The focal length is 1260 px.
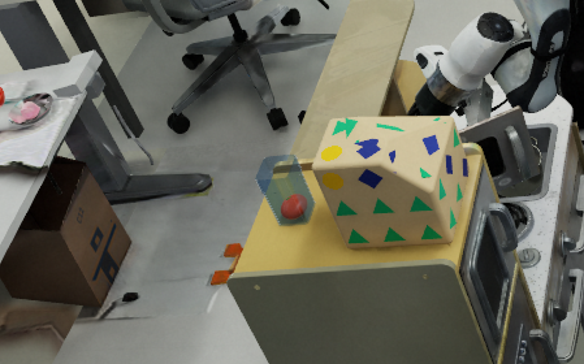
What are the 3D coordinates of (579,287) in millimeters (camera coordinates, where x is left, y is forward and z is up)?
(-591, 2564, -219)

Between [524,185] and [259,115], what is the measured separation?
1.69 m

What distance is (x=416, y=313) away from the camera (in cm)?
198.2

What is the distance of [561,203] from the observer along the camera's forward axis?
2.62 m

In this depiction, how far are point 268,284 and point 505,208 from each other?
417mm

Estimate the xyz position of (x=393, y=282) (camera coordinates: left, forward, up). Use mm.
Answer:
(-156, 1947, -156)

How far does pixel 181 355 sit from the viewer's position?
3.50m

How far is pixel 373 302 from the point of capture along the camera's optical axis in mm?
1989

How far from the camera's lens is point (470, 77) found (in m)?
2.22

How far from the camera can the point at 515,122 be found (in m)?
2.21

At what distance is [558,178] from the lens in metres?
2.64

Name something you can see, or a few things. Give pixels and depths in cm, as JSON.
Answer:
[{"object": "appliance door", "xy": [485, 247], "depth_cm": 205.9}]

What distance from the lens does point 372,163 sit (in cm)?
187.1

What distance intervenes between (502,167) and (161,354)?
1542mm
